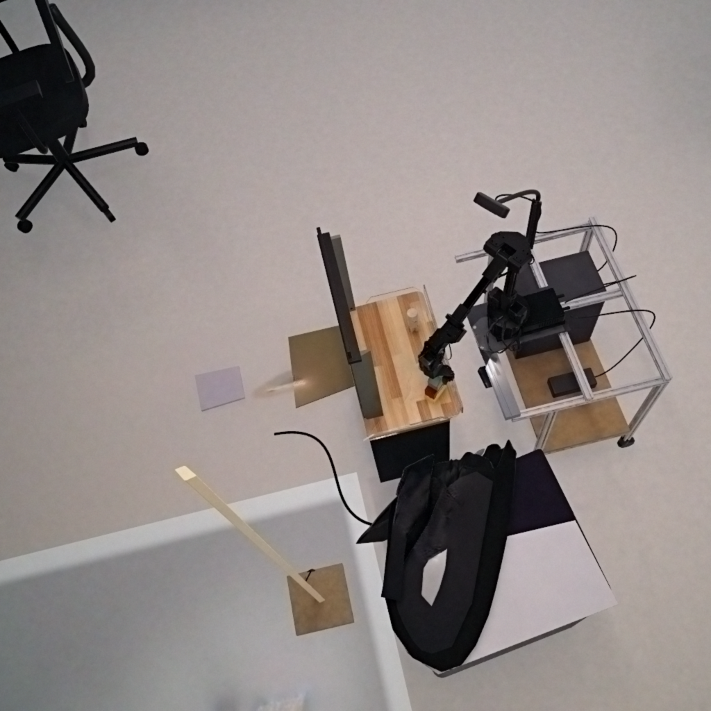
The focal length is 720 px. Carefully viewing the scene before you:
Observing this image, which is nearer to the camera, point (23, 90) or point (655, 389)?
point (655, 389)

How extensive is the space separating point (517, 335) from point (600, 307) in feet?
1.35

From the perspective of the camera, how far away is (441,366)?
1748 millimetres

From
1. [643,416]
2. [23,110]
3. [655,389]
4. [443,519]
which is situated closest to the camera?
[443,519]

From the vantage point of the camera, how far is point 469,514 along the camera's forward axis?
1.75 metres

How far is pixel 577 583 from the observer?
1.71 m

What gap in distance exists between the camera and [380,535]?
203.5 cm

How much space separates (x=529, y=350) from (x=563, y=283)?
27.7 centimetres

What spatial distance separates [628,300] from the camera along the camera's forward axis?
1.97m

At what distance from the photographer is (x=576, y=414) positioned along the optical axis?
2.23 meters

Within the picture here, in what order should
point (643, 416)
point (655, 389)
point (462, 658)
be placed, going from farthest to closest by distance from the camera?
point (643, 416) > point (655, 389) > point (462, 658)

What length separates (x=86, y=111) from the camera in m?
2.68

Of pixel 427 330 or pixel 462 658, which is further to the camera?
pixel 427 330

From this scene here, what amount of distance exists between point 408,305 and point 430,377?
35.3cm

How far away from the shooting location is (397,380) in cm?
194.1

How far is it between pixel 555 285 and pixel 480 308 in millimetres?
271

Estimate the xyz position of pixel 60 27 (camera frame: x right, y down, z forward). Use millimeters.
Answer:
(-1045, -1163, 2540)

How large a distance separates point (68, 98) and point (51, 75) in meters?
0.16

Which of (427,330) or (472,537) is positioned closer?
(472,537)

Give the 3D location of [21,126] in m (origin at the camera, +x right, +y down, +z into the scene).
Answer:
(-1.151, -0.792, 2.472)

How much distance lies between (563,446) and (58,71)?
229.4 cm

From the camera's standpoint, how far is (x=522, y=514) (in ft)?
5.89

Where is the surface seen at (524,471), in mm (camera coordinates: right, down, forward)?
(435, 298, 1845)
